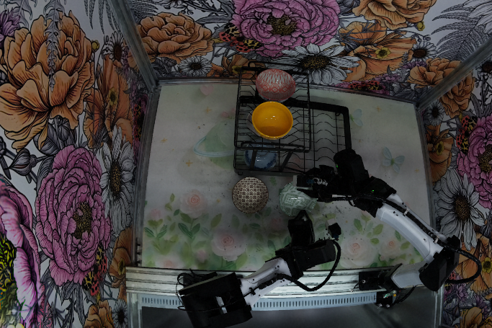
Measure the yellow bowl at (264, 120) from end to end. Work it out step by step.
Real span ≈ 11.2 cm
Edges: (252, 120), (293, 120)
Span in the image = 293 − 252 = 41 px
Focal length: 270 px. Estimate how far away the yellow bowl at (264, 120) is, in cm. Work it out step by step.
Distance = focal length × real span ÷ span in the image = 270 × 11.2 ÷ 41 = 73.8 cm
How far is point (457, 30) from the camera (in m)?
0.64
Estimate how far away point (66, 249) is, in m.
0.49
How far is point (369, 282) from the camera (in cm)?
90.5
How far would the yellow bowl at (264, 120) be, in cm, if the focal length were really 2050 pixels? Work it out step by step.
Distance = focal length × real span ÷ span in the image = 2050 × 11.2 ÷ 41 = 560.0 cm
